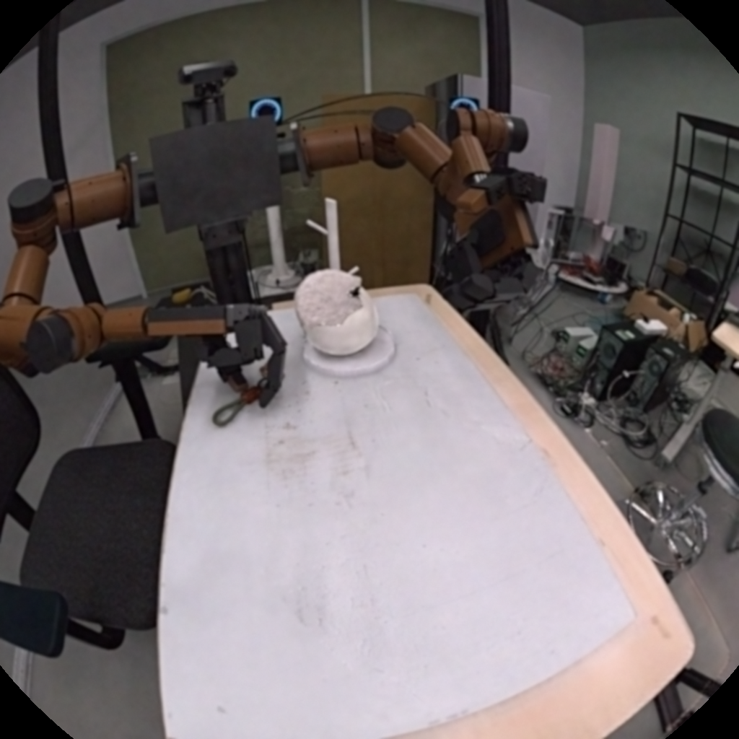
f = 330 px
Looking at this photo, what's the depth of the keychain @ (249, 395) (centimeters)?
49.8
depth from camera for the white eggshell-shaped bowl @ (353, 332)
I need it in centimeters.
51.1
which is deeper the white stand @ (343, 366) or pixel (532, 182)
white stand @ (343, 366)
